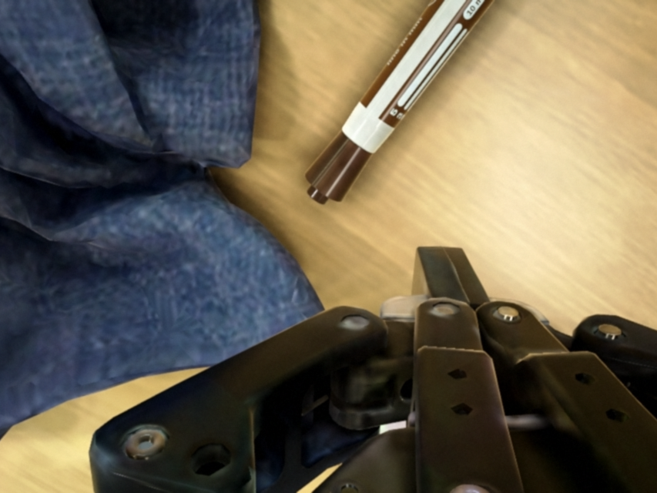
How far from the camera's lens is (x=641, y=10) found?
229 millimetres

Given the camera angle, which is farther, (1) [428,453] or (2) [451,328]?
(2) [451,328]

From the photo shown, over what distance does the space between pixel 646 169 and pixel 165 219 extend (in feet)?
0.629

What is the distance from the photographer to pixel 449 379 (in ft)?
0.307

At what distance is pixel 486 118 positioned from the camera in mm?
245

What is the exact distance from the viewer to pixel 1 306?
0.246 metres

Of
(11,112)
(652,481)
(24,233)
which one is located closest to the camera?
(652,481)

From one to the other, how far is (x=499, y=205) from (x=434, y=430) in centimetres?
19.1

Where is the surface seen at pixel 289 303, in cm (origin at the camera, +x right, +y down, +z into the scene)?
(-1.4, 2.1, 23.0)

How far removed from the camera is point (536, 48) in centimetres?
23.5

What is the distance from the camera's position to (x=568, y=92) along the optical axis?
0.791 ft

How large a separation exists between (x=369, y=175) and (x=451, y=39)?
63mm

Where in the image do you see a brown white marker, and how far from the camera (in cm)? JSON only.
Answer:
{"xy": [434, 50], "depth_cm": 21.9}

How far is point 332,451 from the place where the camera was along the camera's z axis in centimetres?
11.9

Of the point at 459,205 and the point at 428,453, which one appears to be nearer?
the point at 428,453

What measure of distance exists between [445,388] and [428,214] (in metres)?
0.175

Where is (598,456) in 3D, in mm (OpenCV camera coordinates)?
(35, 27, 81)

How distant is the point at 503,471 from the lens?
7.5 centimetres
